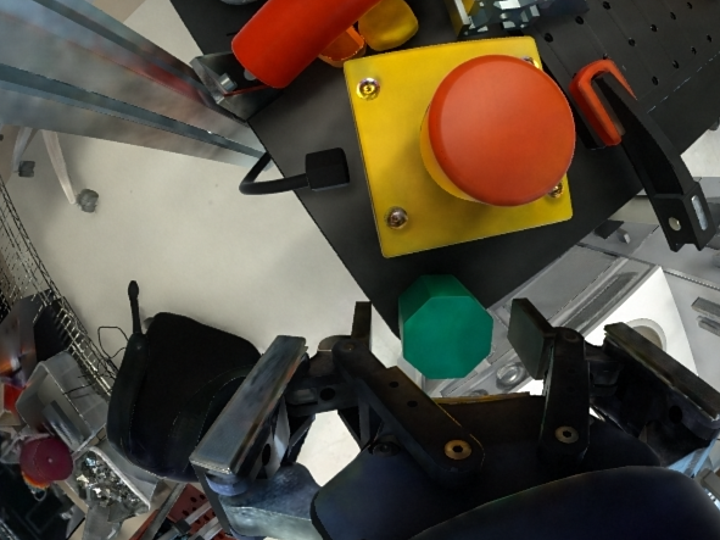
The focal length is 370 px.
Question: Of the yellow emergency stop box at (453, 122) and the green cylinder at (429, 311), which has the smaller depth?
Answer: Going with the yellow emergency stop box.

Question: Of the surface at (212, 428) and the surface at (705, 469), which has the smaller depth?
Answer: Going with the surface at (212, 428).

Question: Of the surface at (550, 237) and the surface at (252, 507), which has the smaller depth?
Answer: Going with the surface at (252, 507).

